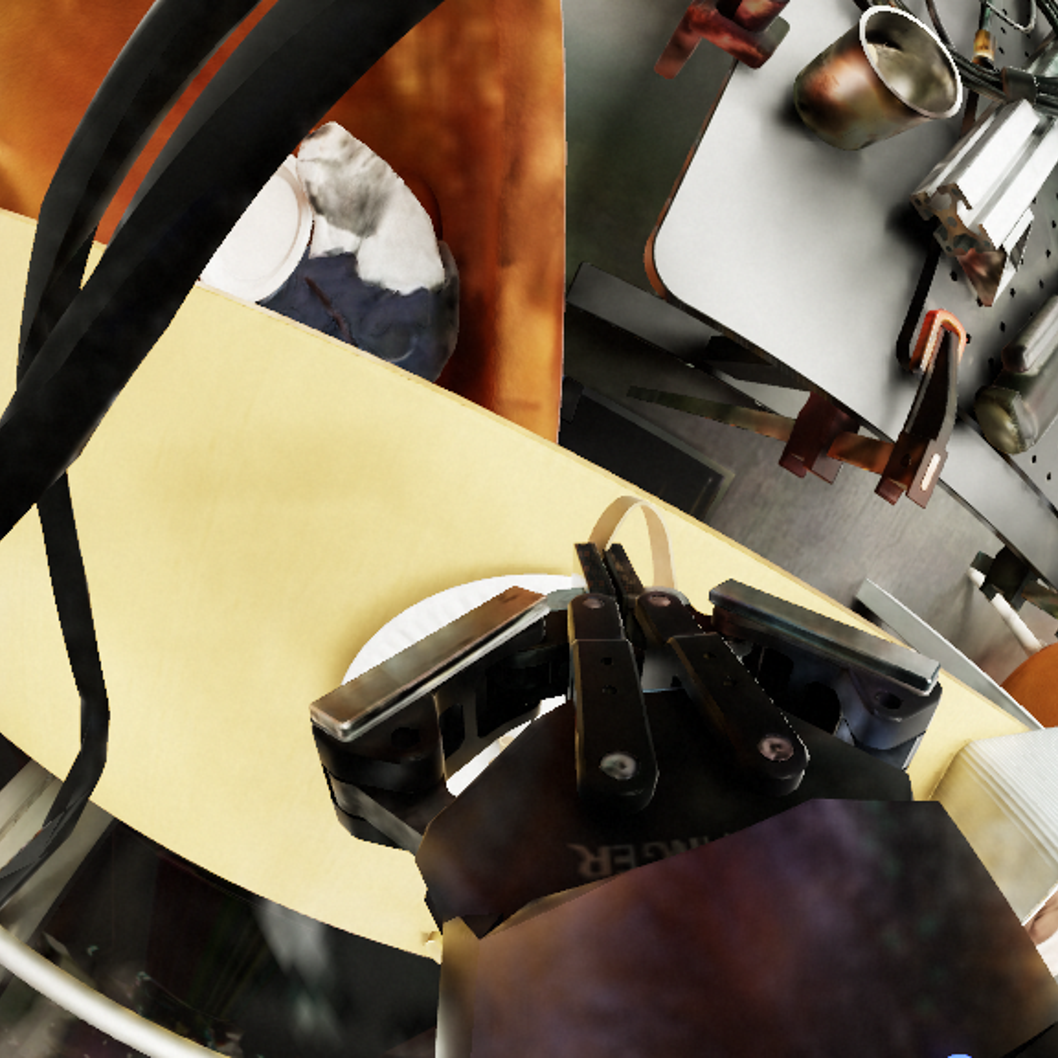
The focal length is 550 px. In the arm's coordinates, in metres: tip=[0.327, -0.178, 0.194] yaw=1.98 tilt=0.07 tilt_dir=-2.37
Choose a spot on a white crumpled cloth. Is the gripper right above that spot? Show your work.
White crumpled cloth: pixel (326, 171)
Spot straight below the gripper: (569, 496)
Gap right in the image ~ -0.188 m
Gap up in the image ~ 0.247 m
Image right, in the arm's axes = (cos(yaw), sin(yaw)) = (cos(1.98), sin(1.98)) = (-0.398, 0.917)
Image up, in the arm's axes = (-sin(yaw), cos(yaw)) = (-0.917, -0.398)
Move = gap right * image right + gap up * image up = -0.188 * (-0.398, 0.917) + 0.247 * (-0.917, -0.398) = (-0.152, -0.271) m
Target = tip + move = (0.327, -0.178) + (-0.152, -0.271) = (0.175, -0.449) m
Length of the move = sqrt((-0.152)**2 + (-0.271)**2) = 0.311 m
Lined up (within 0.02 m)? 0.311 >= 0.02, so no
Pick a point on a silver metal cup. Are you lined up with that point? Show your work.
Silver metal cup: pixel (844, 114)
Spot straight below the gripper: (569, 496)
Gap right in the image ~ 0.130 m
Gap up in the image ~ 0.194 m
Image right, in the arm's axes = (cos(yaw), sin(yaw)) = (cos(1.98), sin(1.98)) = (-0.398, 0.917)
Image up, in the arm's axes = (-sin(yaw), cos(yaw)) = (-0.917, -0.398)
Move = gap right * image right + gap up * image up = 0.130 * (-0.398, 0.917) + 0.194 * (-0.917, -0.398) = (-0.230, 0.042) m
Target = tip + move = (0.327, -0.178) + (-0.230, 0.042) = (0.097, -0.136) m
Length of the move = sqrt((-0.230)**2 + 0.042**2) = 0.234 m
Lined up (within 0.02 m)? 0.234 >= 0.02, so no
